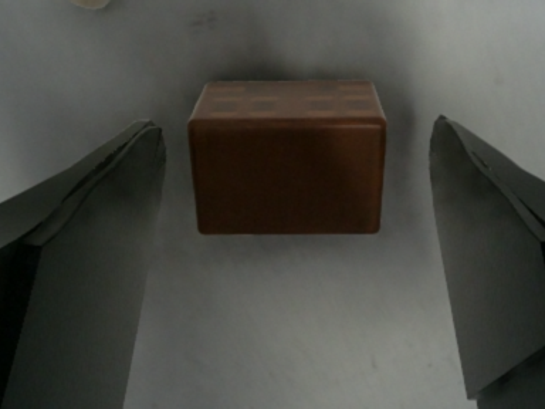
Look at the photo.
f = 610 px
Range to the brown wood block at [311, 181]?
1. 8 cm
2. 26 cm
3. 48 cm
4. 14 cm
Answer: 4
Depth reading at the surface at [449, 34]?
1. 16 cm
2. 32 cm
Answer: 1
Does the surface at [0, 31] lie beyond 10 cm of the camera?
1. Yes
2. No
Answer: 1
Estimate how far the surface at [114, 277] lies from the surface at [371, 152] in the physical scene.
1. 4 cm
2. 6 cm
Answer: 2
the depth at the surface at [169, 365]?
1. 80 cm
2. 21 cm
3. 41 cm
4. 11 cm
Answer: 2
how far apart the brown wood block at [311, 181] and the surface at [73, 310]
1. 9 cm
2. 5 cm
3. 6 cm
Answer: 3
